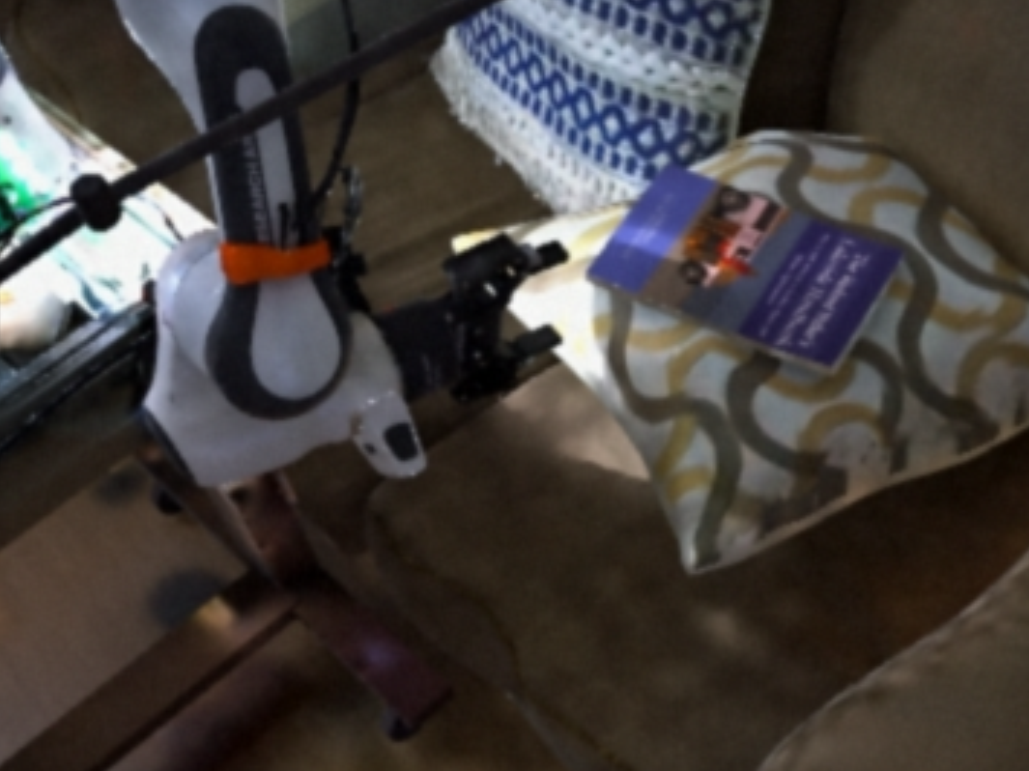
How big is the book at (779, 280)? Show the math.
Physical size ≈ 23.7 cm
Edges: (620, 221), (870, 315)
Size in pixels = sqrt((870 - 620)^2 + (315 - 221)^2) = 267 px
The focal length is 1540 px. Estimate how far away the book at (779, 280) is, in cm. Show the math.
Distance = focal length * physical size / size in pixels = 1540 * 23.7 / 267 = 136.7 cm
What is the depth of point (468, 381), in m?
1.26
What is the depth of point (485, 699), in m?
1.95
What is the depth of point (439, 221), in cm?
175.0
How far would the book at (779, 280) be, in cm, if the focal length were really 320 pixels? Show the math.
Distance = focal length * physical size / size in pixels = 320 * 23.7 / 267 = 28.4 cm
